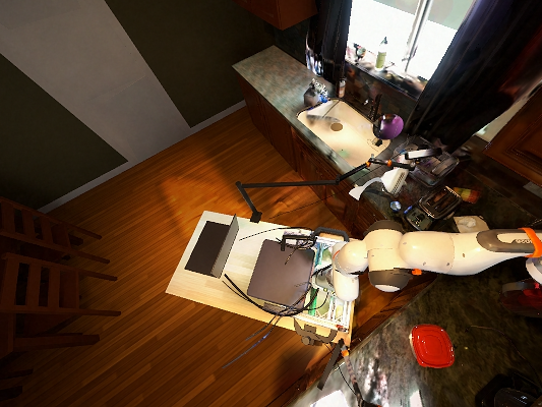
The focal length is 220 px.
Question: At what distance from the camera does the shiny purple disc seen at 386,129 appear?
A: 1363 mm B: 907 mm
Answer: A

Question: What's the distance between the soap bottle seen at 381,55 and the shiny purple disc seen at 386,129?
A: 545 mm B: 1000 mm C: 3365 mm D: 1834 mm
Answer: A

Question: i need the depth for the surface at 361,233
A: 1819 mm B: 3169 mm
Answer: A

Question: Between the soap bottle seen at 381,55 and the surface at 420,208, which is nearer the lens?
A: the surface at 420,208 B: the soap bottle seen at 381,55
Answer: A

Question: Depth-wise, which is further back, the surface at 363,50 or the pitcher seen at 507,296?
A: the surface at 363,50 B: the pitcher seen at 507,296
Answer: A

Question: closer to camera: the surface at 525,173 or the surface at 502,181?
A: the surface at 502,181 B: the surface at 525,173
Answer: B

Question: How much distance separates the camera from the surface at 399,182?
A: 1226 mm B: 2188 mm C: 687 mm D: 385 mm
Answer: A

